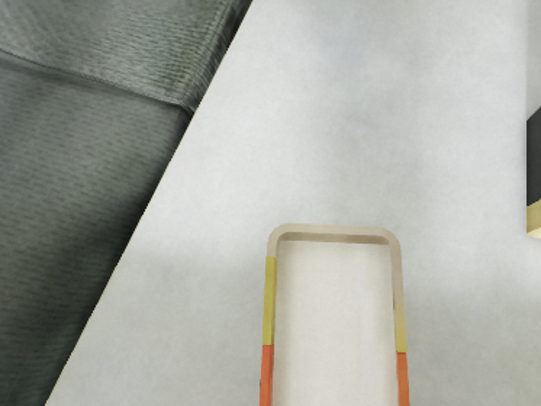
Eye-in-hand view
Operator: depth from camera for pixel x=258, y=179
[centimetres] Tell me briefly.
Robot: It's roughly 40.9 cm from the lens.
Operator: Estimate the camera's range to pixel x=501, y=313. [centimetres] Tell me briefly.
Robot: Roughly 26.2 cm.
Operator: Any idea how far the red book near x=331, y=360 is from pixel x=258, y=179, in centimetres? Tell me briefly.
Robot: The distance is about 34.0 cm.
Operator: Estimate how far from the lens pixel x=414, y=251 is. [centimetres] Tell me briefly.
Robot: Roughly 31.6 cm from the viewpoint.
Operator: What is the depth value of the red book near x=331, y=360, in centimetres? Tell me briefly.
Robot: 7.8 cm from the camera.
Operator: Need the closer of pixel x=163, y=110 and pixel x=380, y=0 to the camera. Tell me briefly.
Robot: It's pixel x=380, y=0.
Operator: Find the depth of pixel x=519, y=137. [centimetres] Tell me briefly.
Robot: Its depth is about 32.6 cm.
